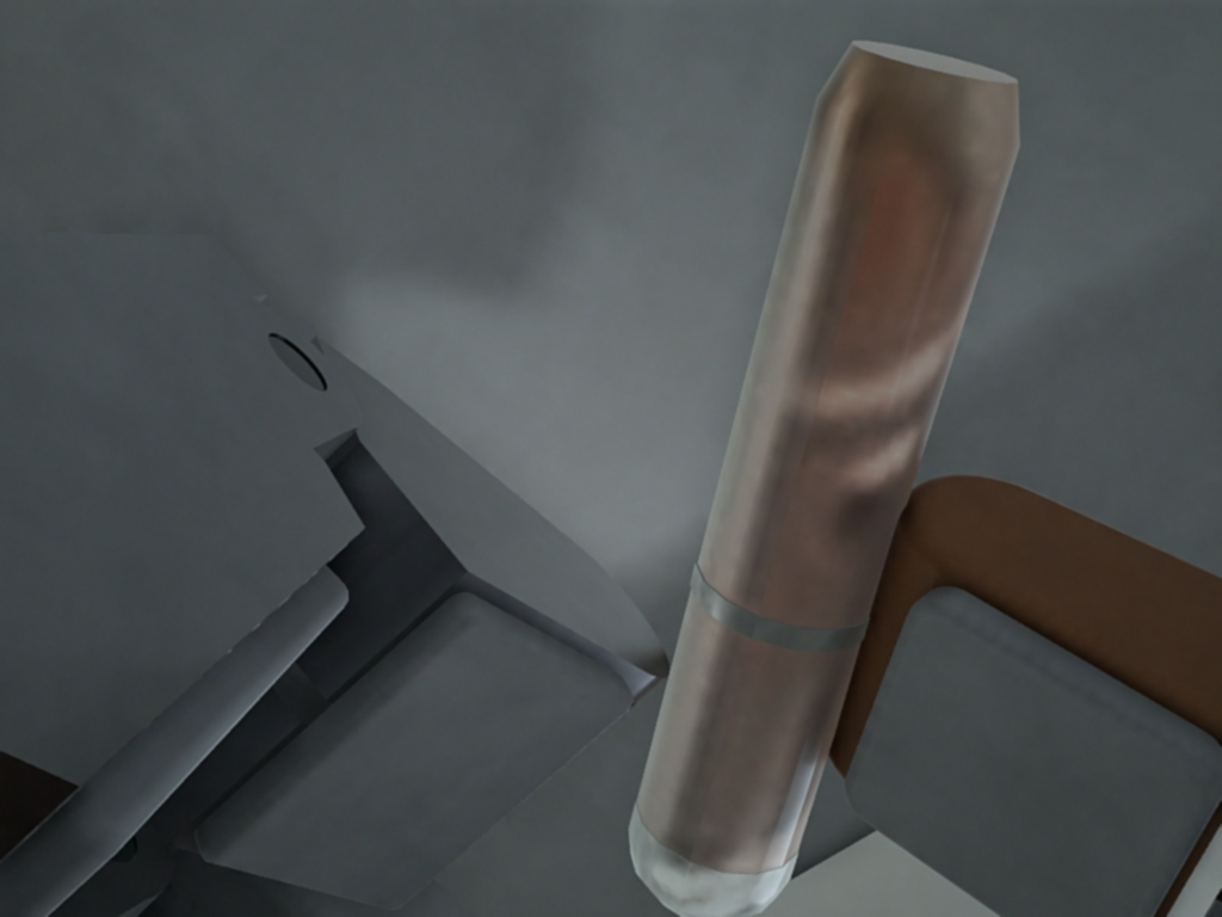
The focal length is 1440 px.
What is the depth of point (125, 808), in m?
0.050
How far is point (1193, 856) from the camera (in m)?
0.100
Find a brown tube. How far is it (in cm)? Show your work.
Location: (787, 659)
Edge pixels: (724, 458), (900, 512)
Size in pixels = √((900 − 724)² + (512 − 458)²) = 184 px
Real size ≈ 1.4 cm
Distance = focal length × real size / size in pixels = 1440 × 1.4 / 184 = 11.0 cm
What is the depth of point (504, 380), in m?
0.168
